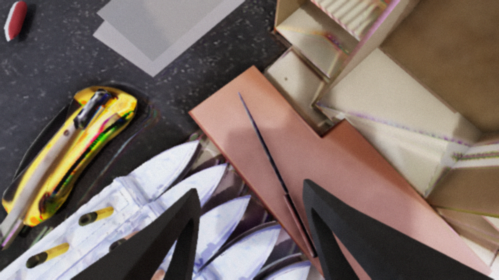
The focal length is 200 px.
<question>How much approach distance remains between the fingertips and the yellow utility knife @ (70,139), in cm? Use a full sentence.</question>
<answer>The gripper's remaining advance to be level with the yellow utility knife @ (70,139) is 6.8 cm.</answer>
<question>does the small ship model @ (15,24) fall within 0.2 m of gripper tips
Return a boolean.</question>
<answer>False</answer>
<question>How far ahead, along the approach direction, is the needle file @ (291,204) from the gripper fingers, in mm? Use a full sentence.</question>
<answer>Along the tool axis, the needle file @ (291,204) sits beyond the tool tip by 16 mm.</answer>
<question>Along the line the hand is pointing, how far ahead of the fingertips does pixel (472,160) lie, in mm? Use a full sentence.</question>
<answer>The fingertips would come level with pixel (472,160) after a forward move of 36 mm.</answer>
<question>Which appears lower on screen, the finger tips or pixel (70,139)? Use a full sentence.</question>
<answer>In the image, the finger tips appear lower than pixel (70,139).</answer>
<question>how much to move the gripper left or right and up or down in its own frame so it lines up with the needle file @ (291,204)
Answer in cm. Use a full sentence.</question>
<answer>It's 3.0 cm to the right and 2.9 cm down in the gripper's frame.</answer>
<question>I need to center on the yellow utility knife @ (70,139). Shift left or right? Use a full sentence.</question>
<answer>For alignment with the yellow utility knife @ (70,139), the direction of travel is left.</answer>
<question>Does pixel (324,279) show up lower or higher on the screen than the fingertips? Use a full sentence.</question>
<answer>In the picture, pixel (324,279) appears lower than the fingertips.</answer>
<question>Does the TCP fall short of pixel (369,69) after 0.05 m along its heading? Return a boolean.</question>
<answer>True</answer>
